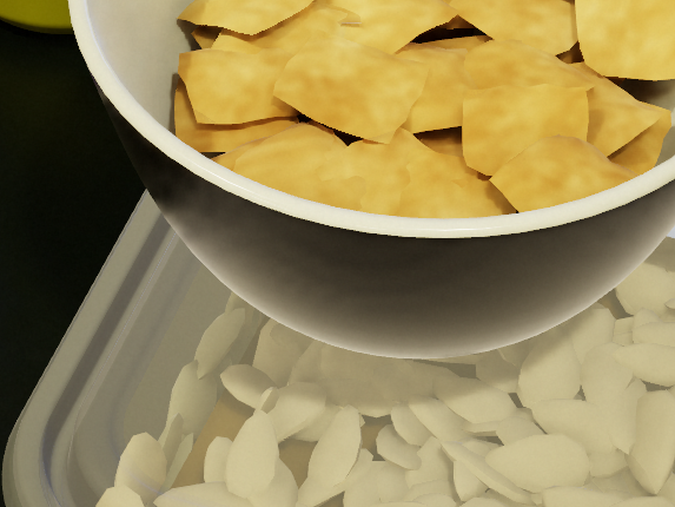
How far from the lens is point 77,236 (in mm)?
573

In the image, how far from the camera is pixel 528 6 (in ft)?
1.52

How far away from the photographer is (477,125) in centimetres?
43.9

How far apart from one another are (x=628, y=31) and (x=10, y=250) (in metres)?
0.17

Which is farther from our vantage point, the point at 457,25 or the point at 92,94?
the point at 92,94

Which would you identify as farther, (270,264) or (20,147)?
(20,147)

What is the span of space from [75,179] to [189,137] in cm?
14.1

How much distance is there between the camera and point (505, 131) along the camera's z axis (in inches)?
17.26

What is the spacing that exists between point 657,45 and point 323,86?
0.195 feet

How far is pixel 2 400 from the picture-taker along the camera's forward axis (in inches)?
21.31

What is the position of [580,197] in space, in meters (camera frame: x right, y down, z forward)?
(0.039, -0.009, 0.427)

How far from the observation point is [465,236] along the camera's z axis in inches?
15.52

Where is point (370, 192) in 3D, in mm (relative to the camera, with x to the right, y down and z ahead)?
(5, -10, 434)

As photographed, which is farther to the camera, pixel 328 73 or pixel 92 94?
pixel 92 94

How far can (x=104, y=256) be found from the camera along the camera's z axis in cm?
56.9

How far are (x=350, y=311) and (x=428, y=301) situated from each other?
14 mm

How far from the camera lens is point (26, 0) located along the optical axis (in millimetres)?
601
